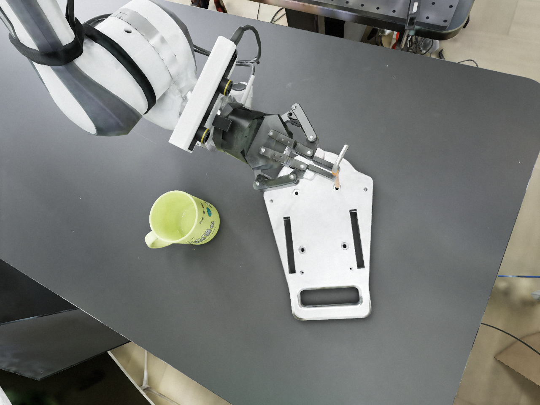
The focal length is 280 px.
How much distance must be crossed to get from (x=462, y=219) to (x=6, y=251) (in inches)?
36.19

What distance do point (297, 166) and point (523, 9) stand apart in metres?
1.581

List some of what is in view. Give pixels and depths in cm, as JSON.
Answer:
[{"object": "silver metal plate", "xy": [324, 214], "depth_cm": 48.2}, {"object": "yellow green mug", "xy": [201, 220], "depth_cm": 46.2}]

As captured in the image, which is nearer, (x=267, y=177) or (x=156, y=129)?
(x=267, y=177)

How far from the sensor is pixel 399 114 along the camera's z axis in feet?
1.660

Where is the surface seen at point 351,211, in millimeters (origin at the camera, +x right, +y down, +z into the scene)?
(136, 15, 474)

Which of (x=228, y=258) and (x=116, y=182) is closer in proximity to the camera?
(x=228, y=258)

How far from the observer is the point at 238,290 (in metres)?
0.510

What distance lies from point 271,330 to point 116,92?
1.371 ft

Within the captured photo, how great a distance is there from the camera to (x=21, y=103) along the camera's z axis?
2.321 ft

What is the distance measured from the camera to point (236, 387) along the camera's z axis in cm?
48.2

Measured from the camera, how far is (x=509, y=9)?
1245mm

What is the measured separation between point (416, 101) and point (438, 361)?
0.426m

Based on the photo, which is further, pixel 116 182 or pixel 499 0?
pixel 499 0

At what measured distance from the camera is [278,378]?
471 millimetres

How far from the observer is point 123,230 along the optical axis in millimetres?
582

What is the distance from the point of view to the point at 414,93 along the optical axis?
1.664 feet

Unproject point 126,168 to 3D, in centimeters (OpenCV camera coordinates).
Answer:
(-30.6, -7.3, 60.7)
